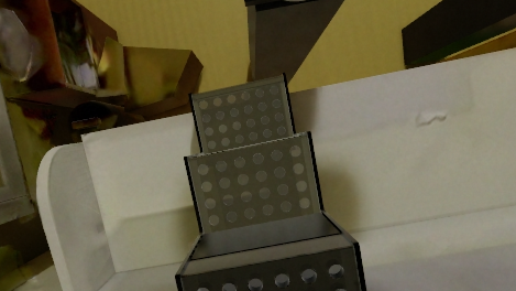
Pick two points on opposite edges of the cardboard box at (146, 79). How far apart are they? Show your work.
Physical size ≈ 39.1 cm
Opposite edges: (97, 71), (194, 87)
Size in the image = √((194 − 97)² + (87 − 71)²) = 98 px
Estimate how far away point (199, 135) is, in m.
0.51
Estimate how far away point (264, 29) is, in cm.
64.1
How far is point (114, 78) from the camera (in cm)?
122.7
